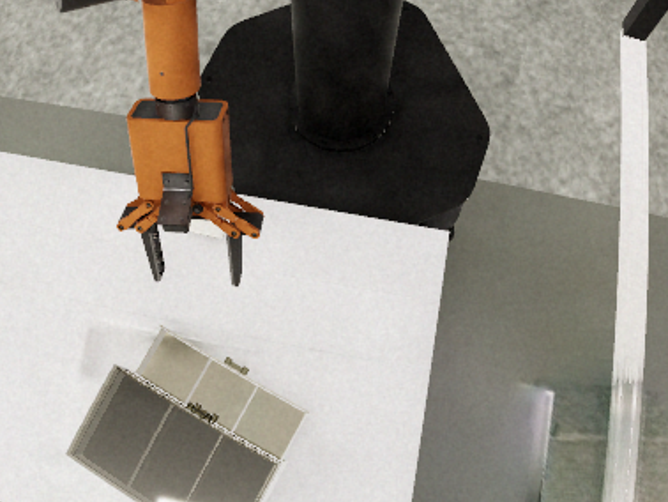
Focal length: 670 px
Operator: Work out which of the spot at pixel x=428, y=53 and the spot at pixel x=329, y=6 is closer to the camera. Return JSON.
Robot: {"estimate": "spot at pixel x=329, y=6"}
Operator: When you look at this picture and think about how far things are from the camera, which would you say is nearer, the spot at pixel x=412, y=393 or the drawer box @ x=186, y=467? Return JSON.
Robot: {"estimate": "drawer box @ x=186, y=467"}
Operator: camera to the spot at pixel x=297, y=36 distance pls
(in millimeters) Return JSON.
Robot: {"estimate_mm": 912}
Operator: Depth of the spot at pixel x=345, y=126 from the viewer (millimeters)? Return JSON.
Robot: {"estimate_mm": 1102}
Operator: Is the spot at pixel x=430, y=34 more than 700 mm from where the picture was taken? Return JSON.
Robot: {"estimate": true}
Operator: The spot at pixel x=345, y=126 to the drawer box @ x=186, y=467, how far (millimeters)? Return JSON.
Robot: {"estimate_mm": 617}
Operator: What's the z-distance of the spot at pixel x=165, y=69 from the camera (millimeters)? Return JSON.
Robot: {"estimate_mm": 501}
